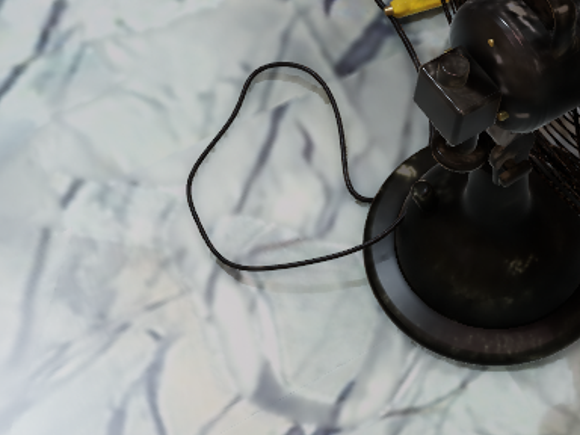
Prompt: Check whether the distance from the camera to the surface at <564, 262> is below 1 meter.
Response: Nope.

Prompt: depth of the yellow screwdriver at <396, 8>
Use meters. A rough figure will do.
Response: 2.7

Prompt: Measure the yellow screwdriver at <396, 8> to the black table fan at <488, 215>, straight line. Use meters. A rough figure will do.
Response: 0.3

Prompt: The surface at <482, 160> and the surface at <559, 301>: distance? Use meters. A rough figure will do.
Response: 0.3

